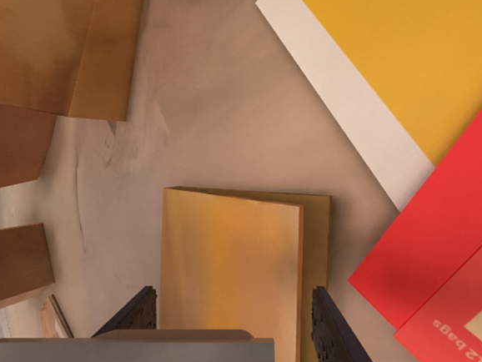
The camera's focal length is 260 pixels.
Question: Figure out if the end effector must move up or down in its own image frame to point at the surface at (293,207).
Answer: up

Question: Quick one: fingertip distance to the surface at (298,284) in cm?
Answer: about 6.0 cm

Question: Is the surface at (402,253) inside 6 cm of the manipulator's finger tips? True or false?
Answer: false

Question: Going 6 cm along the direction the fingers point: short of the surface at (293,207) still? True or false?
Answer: false

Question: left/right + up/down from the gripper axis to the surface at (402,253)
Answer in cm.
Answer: right 9.6 cm, up 2.0 cm

